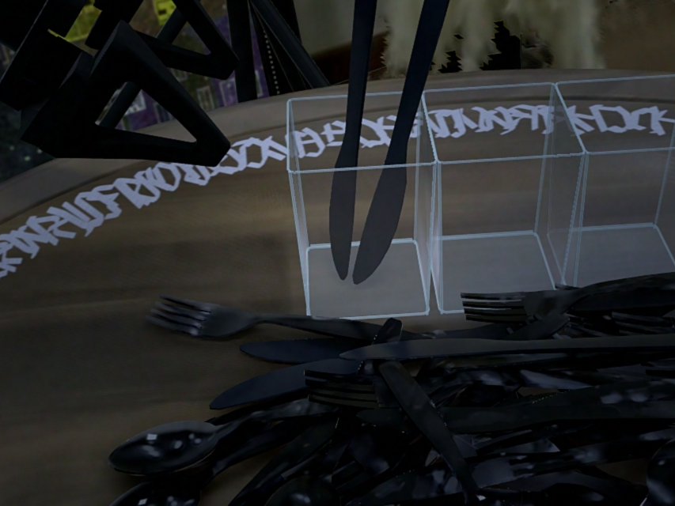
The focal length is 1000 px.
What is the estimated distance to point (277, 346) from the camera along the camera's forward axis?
53.7cm

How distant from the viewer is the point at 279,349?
0.535m

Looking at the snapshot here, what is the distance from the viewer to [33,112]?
43.6 centimetres

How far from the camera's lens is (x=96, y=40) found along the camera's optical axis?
0.535 metres

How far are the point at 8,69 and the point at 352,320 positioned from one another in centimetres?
21.4

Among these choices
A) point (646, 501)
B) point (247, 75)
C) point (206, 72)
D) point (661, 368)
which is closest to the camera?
point (646, 501)

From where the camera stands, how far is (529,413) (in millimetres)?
428

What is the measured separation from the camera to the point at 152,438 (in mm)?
476

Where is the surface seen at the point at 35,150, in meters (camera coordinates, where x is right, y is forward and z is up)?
(-0.363, 1.204, 0.123)

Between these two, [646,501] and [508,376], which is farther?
[508,376]

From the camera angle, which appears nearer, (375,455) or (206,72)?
(375,455)

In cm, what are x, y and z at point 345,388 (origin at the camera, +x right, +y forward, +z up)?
(0.4, 45.1, -6.2)

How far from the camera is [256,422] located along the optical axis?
0.470 meters

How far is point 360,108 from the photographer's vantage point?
53.8cm

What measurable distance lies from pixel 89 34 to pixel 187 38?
2.438 feet

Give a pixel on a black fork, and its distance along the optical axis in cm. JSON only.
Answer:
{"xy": [549, 304], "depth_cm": 51.9}

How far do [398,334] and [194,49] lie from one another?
2.829ft

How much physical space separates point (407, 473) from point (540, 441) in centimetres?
6.2
